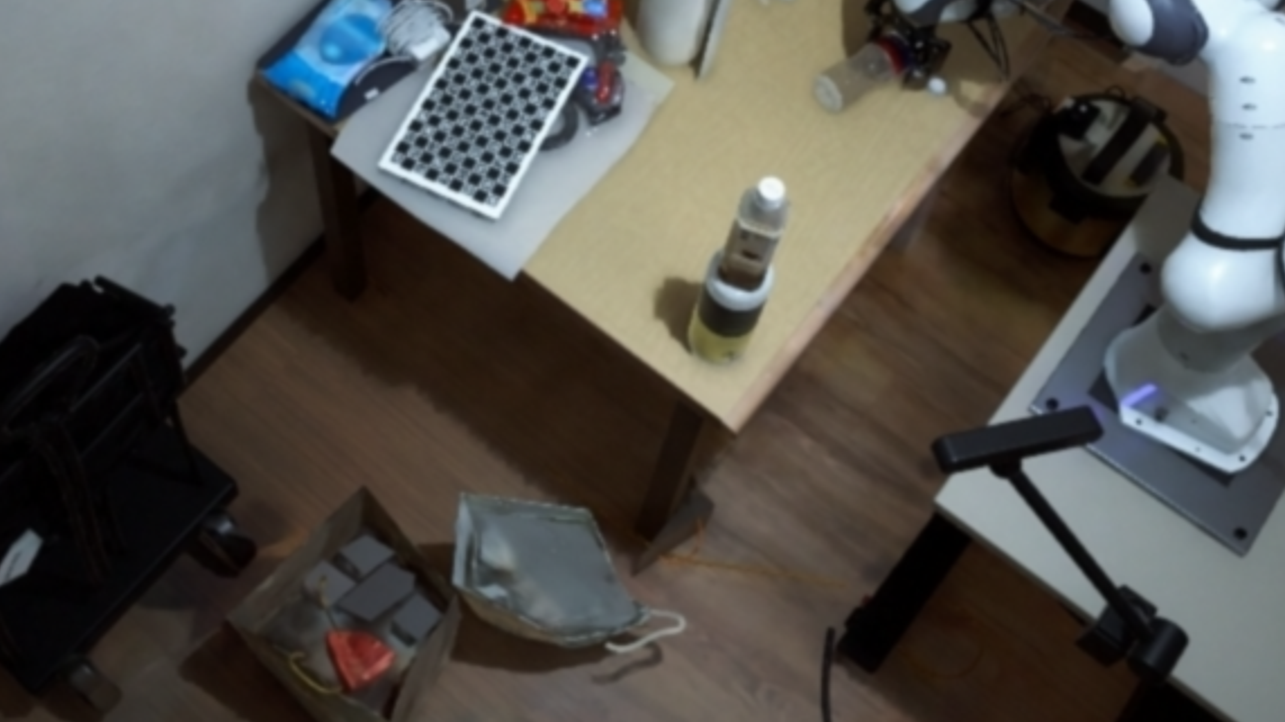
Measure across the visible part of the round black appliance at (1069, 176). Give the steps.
True size ≈ 33.7 cm
Edges: (1006, 182), (1183, 168)
Size in pixels = √((1183 − 1006)² + (182 − 168)²) = 178 px
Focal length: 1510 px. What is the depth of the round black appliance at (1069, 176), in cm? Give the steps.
Depth = focal length × true size ÷ size in pixels = 1510 × 33.7 ÷ 178 = 285.9 cm
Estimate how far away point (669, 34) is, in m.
2.286
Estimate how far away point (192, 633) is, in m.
2.658
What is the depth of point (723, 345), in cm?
204.0
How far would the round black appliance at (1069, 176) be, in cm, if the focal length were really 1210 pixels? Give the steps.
Depth = focal length × true size ÷ size in pixels = 1210 × 33.7 ÷ 178 = 229.1 cm
